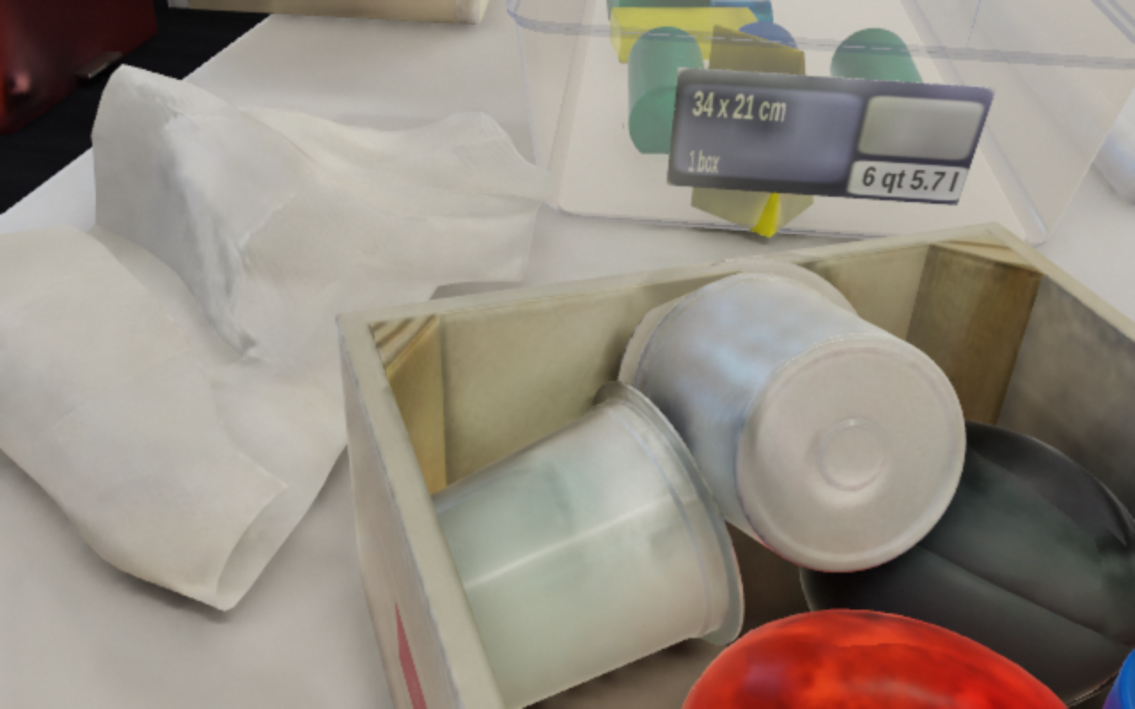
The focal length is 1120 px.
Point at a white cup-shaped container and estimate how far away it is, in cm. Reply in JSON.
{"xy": [862, 428], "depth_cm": 16.6}
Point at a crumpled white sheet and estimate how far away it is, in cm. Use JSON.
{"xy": [188, 440], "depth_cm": 21.2}
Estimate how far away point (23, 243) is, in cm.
29.1
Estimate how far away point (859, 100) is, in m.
0.307
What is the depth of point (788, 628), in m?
0.157
